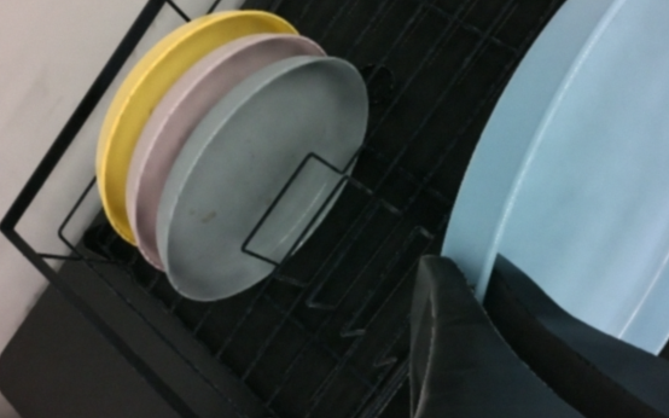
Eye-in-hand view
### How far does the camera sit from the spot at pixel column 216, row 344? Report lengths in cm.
43.0

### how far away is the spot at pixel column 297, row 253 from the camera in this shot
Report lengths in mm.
424

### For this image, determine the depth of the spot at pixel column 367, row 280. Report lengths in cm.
40.5

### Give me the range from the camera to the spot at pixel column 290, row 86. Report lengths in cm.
31.2

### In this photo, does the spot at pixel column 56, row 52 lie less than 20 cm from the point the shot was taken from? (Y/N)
N

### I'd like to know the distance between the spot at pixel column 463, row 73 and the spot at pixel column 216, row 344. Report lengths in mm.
304

